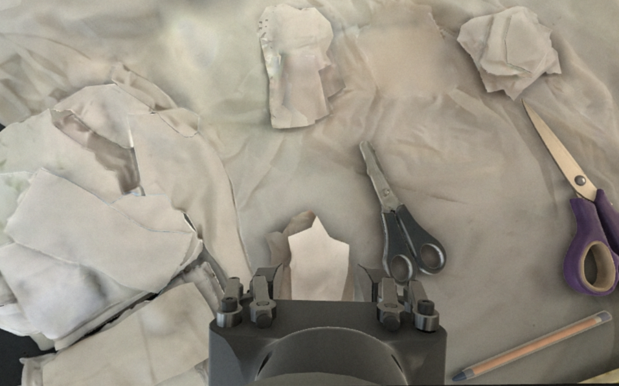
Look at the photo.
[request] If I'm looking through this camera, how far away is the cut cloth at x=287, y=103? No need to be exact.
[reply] About 28 centimeters.
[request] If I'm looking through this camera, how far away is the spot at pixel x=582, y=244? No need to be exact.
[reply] About 26 centimeters.
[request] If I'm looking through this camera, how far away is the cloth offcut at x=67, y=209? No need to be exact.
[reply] About 22 centimeters.
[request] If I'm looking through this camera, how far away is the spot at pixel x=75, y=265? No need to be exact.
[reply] About 23 centimeters.
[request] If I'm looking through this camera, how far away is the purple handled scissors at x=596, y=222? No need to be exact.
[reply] About 26 centimeters.
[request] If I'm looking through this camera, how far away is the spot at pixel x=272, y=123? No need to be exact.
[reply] About 29 centimeters.
